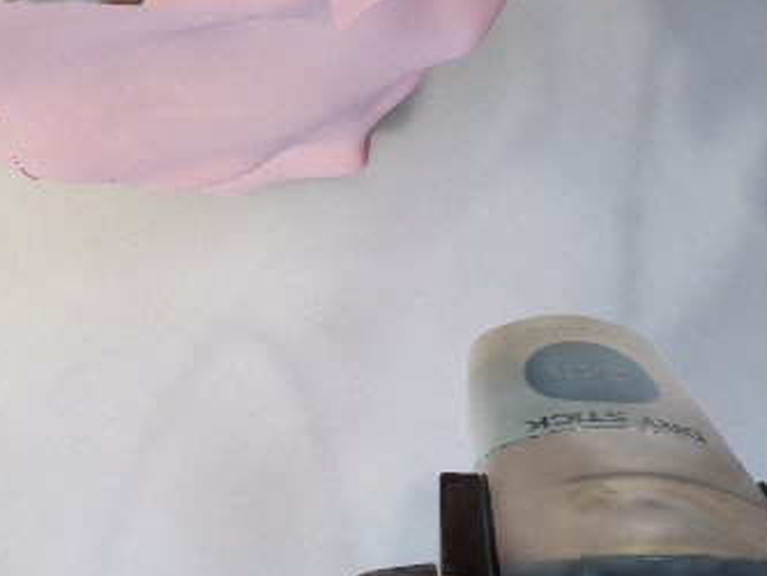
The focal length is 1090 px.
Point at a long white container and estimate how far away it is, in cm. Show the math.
Location: (556, 385)
Opposite edges: (465, 394), (685, 386)
Size in the image = √((685 − 465)² + (394 − 386)²) = 220 px
True size ≈ 4.2 cm
Depth = focal length × true size ÷ size in the image = 1090 × 4.2 ÷ 220 = 20.8 cm
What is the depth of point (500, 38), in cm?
41.9
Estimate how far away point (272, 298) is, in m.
0.452
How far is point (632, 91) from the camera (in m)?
0.422
